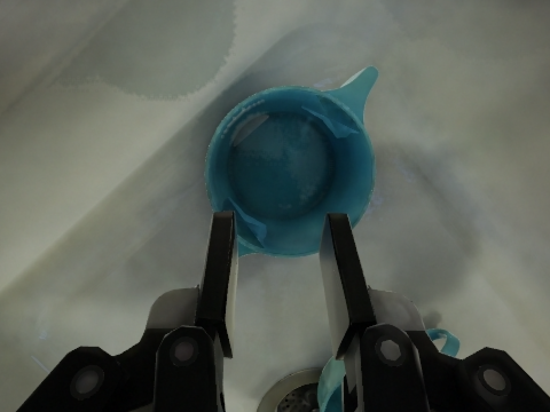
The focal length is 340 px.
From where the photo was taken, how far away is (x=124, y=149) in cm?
16.1

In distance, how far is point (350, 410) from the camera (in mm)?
82

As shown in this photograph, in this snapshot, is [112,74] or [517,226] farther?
[517,226]

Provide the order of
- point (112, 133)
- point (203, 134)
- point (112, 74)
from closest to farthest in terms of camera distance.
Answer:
point (112, 74) → point (112, 133) → point (203, 134)

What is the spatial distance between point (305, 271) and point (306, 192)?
0.065m

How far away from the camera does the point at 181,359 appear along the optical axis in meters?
0.068

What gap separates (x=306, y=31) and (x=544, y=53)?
4.97 inches

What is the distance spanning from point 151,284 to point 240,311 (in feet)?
0.244

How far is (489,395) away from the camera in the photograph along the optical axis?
0.215ft

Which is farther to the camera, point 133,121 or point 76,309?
point 76,309

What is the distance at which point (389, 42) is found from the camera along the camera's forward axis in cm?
20.4

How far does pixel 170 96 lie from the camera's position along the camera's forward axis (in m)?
0.146

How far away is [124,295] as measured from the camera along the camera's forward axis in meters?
0.267

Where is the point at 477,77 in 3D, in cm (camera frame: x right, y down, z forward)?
(9.7, -6.2, 16.7)

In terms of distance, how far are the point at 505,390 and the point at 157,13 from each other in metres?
0.114

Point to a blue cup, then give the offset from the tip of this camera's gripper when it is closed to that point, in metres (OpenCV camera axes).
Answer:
[307, 163], offset (0.023, -0.040, 0.143)

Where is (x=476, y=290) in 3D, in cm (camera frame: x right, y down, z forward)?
(16.1, 6.8, 28.0)

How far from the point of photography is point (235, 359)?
286mm
